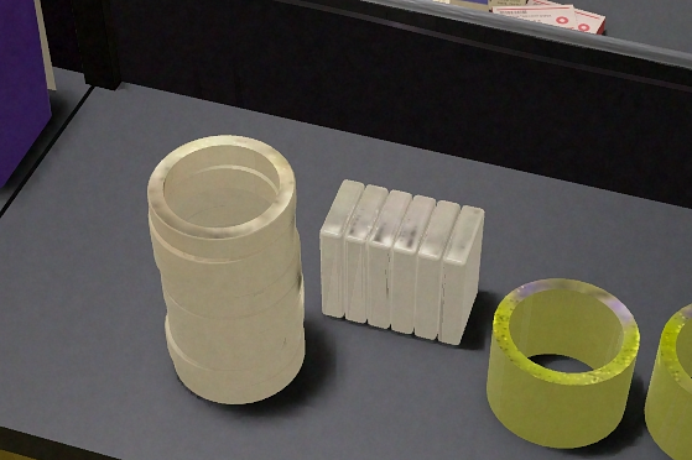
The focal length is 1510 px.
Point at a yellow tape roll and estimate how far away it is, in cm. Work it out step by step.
Position in the image: (605, 332)
Endpoints: (553, 447), (572, 279)
Apparent size = √((572 − 553)² + (447 − 279)²) = 169 px
Physical size ≈ 11.4 cm
Distance from the camera = focal length × physical size / apparent size = 1510 × 11.4 / 169 = 101.9 cm
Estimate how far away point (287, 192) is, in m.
0.942
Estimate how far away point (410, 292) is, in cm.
104.2
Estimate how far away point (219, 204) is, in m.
1.010
